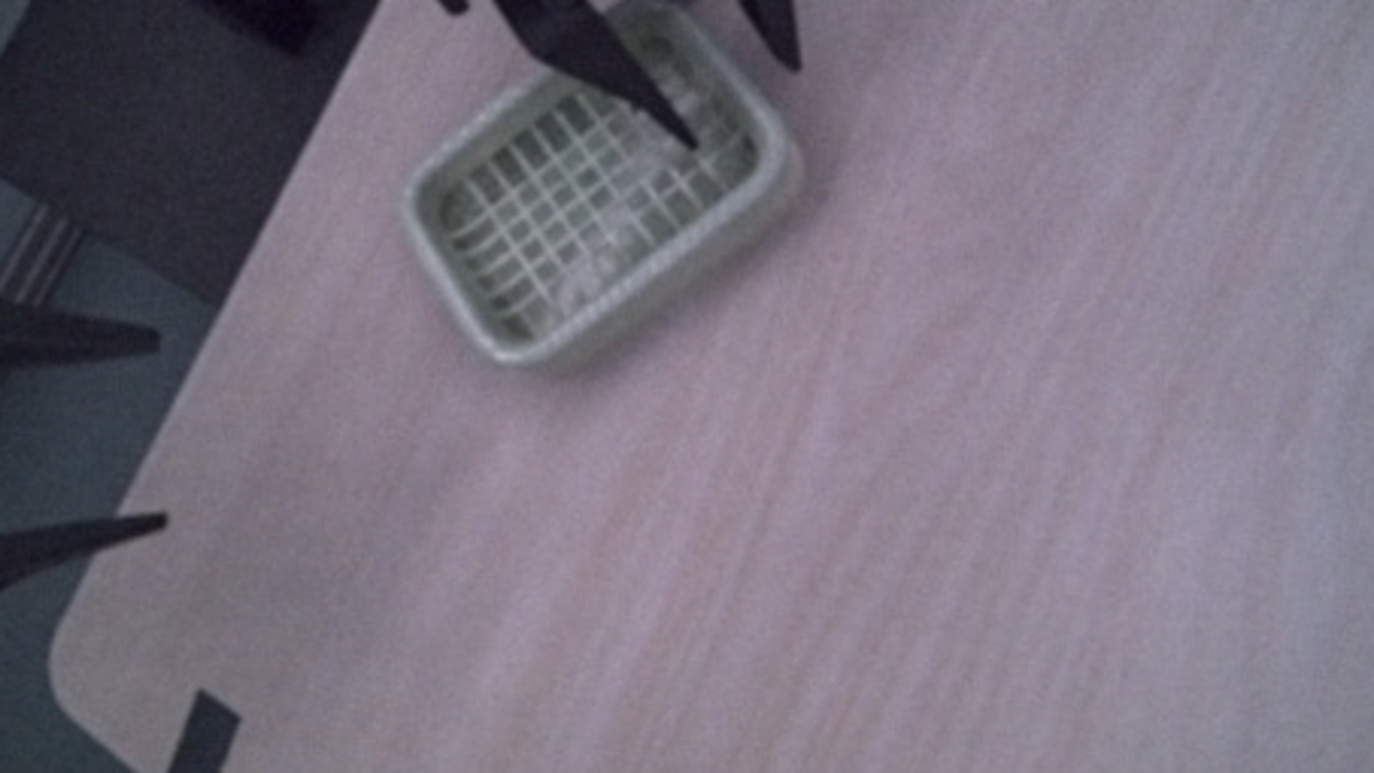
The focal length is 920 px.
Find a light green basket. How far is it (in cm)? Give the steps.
Location: (589, 322)
Edge pixels: (445, 302), (748, 75)
Apparent size = √((748 - 445)² + (302 - 75)²) = 379 px
Actual size ≈ 12.0 cm
Depth = focal length × actual size / apparent size = 920 × 12.0 / 379 = 29.1 cm
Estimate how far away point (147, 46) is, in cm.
90.0
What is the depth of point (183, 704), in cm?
33.4
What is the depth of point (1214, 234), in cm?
27.1
